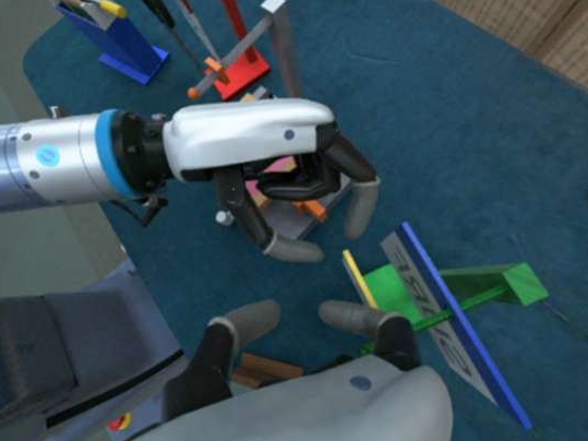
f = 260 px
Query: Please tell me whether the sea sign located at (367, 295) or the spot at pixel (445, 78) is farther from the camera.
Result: The spot at pixel (445, 78).
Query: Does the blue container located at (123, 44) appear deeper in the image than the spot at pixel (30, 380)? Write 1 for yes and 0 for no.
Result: 1
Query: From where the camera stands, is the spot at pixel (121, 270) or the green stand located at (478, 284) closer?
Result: The green stand located at (478, 284).
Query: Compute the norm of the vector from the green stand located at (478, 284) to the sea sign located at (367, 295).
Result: Approximately 9.7 centimetres.
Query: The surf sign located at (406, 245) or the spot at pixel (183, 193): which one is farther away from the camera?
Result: The spot at pixel (183, 193).
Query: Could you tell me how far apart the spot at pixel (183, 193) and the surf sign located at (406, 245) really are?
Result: Approximately 38.8 centimetres.
